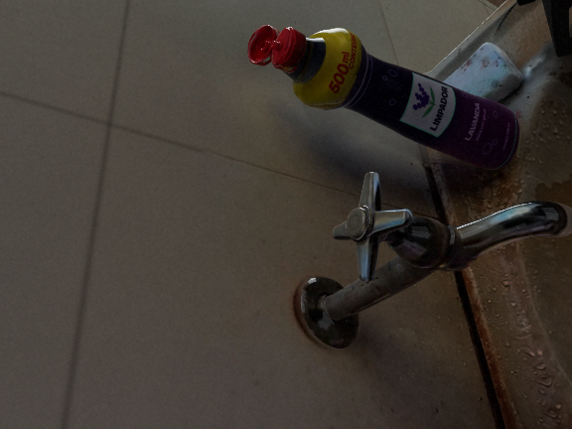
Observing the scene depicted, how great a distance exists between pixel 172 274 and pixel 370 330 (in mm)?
151

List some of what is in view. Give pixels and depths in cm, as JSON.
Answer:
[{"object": "purple cleaner bottle", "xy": [419, 105], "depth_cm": 36.1}, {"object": "silver tap handle", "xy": [368, 237], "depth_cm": 20.1}]

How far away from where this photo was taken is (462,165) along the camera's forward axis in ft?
1.51

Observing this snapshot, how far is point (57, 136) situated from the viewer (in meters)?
0.26

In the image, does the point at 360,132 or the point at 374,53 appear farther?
the point at 374,53

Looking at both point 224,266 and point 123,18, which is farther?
point 123,18

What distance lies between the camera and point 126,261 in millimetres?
247

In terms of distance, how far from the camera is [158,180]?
0.28 m

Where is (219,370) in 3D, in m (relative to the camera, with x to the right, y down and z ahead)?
(-0.037, 0.087, 0.245)

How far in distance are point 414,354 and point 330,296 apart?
0.09 meters

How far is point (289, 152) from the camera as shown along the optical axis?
1.202 feet

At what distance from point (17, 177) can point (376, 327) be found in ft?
0.82

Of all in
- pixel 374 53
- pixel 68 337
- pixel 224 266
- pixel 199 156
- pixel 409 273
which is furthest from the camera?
pixel 374 53

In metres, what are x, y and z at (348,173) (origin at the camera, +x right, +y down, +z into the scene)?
(0.055, -0.037, 0.396)

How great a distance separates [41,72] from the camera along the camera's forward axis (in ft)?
0.91

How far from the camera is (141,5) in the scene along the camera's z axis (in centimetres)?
35.5

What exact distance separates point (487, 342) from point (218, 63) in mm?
323

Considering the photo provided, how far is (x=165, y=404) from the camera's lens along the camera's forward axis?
0.22 m
